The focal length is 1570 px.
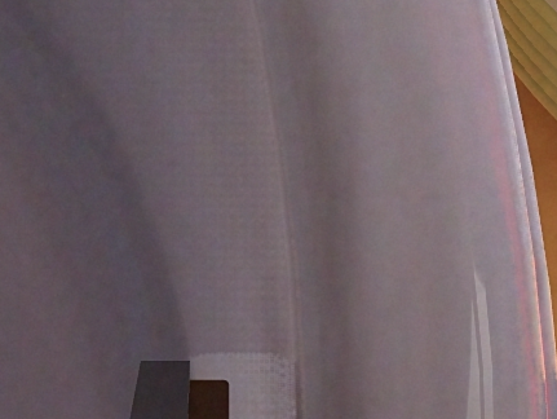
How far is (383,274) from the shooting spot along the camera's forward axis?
9.6 cm

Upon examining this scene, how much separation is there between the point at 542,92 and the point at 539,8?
0.131 ft

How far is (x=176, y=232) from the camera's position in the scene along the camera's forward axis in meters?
0.206

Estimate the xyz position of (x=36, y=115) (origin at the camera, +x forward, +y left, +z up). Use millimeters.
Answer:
(242, 37, 14)

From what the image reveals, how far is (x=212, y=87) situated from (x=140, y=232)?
3.32 inches

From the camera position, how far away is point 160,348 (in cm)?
22.5

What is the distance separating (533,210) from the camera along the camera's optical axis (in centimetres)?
11.3

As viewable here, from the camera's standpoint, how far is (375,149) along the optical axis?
0.324 ft

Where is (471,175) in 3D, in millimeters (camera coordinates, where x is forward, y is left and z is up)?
(99, -12, 2)

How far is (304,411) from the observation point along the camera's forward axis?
0.323 ft

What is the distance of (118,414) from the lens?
0.228 meters

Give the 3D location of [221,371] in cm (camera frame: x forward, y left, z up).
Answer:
(18.4, 0.7, -1.9)

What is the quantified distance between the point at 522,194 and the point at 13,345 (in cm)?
14.5

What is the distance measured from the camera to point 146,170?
8.48 inches

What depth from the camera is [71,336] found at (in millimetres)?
234
